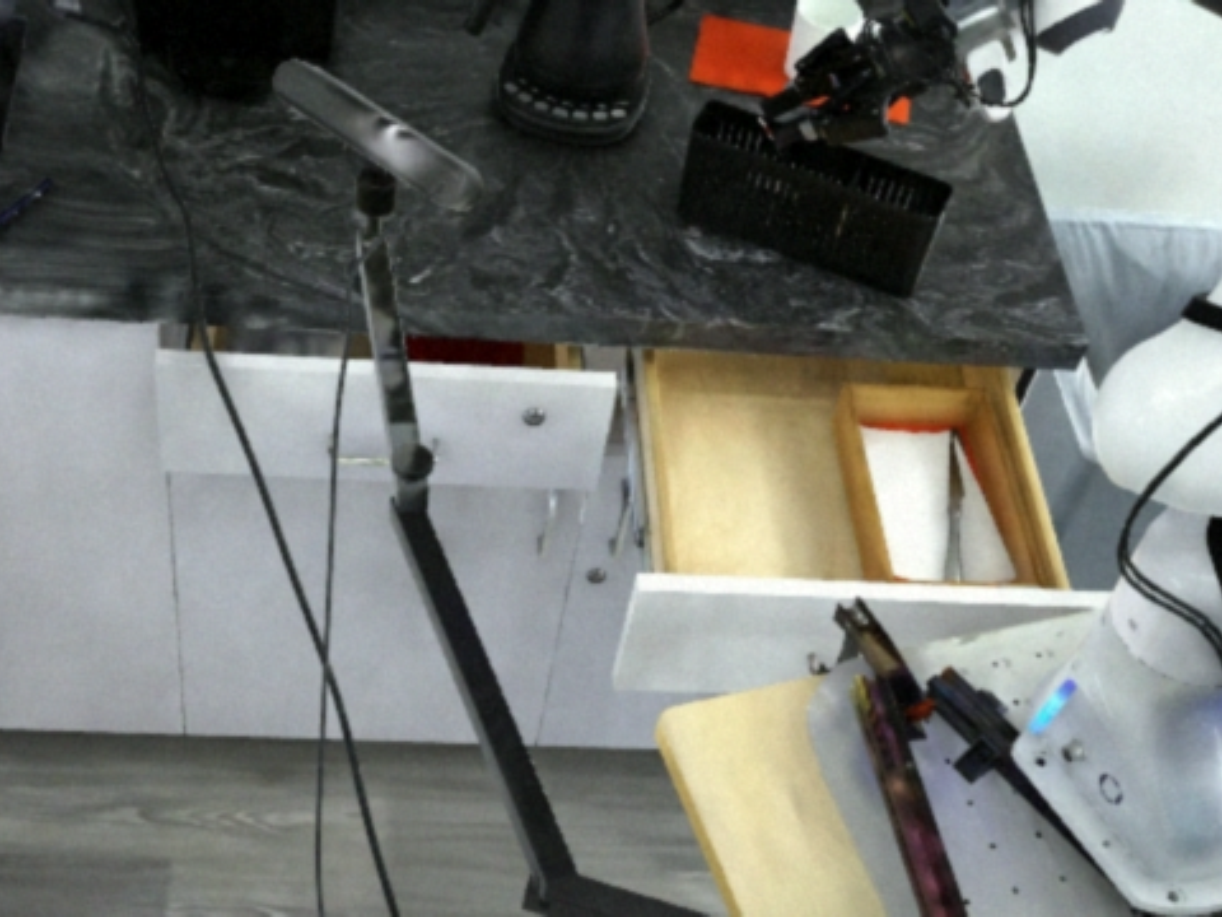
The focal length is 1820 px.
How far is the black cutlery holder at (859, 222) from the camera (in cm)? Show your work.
True size ≈ 25.7 cm
Edges: (685, 153), (934, 244)
Size in the image = √((934 − 685)² + (244 − 153)²) = 265 px
Depth = focal length × true size ÷ size in the image = 1820 × 25.7 ÷ 265 = 176.5 cm
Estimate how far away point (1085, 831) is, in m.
1.334
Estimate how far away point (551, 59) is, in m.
1.895
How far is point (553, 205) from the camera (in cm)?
185.0
